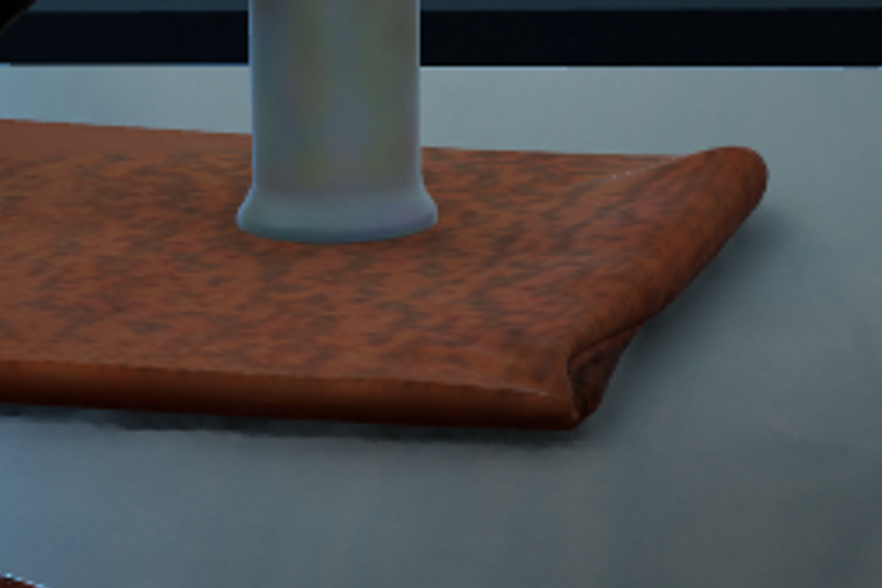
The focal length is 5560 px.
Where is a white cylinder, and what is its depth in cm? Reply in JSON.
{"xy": [309, 169], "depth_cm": 80.1}
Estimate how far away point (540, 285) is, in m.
0.768
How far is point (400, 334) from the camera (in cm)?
74.9
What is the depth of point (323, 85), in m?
0.797
